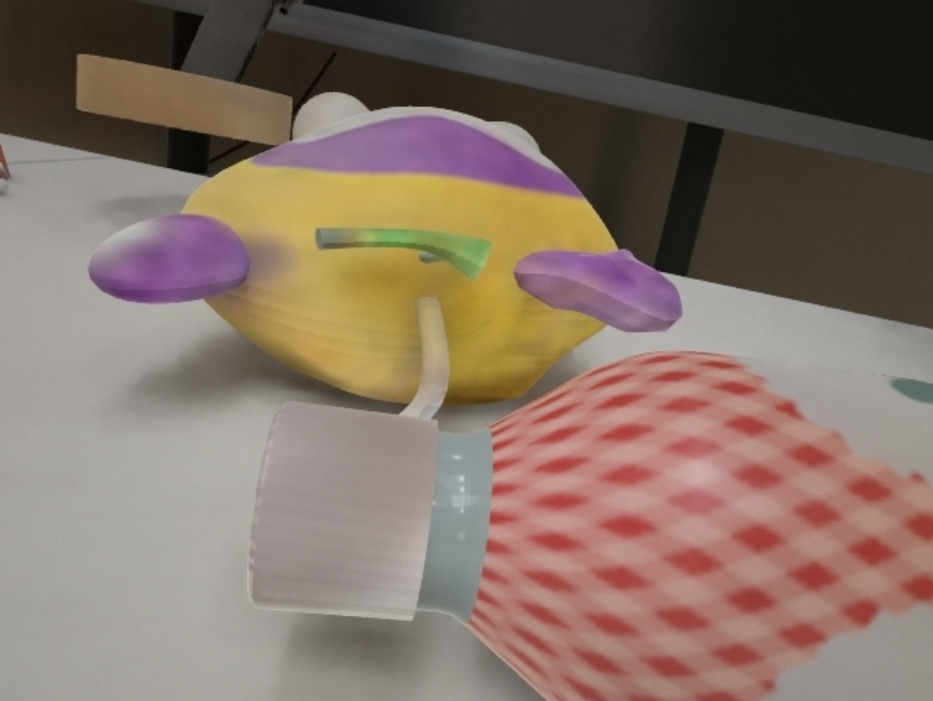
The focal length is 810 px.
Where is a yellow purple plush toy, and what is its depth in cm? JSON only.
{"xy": [455, 283], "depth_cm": 22.1}
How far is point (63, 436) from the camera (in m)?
0.189
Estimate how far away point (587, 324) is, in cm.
26.2
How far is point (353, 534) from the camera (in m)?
0.106
